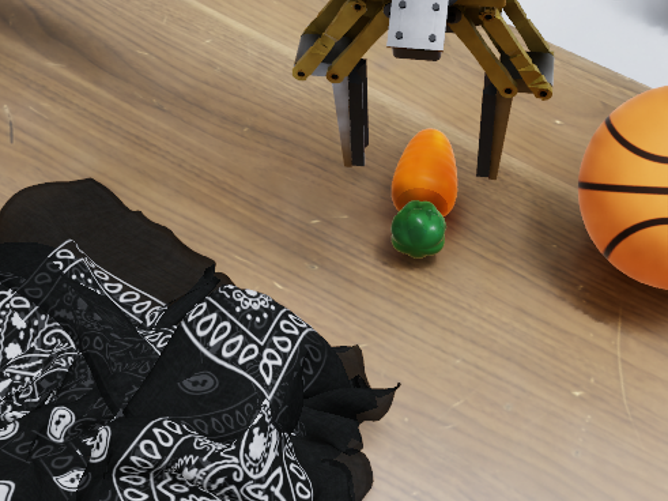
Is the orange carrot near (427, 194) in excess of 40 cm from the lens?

yes

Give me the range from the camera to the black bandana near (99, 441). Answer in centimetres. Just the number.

59.2

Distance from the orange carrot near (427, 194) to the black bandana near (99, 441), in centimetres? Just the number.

24.5

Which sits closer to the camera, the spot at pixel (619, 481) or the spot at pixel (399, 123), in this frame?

spot at pixel (619, 481)

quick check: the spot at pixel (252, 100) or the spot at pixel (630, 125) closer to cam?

spot at pixel (630, 125)

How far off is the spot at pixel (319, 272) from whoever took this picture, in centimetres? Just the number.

72.7

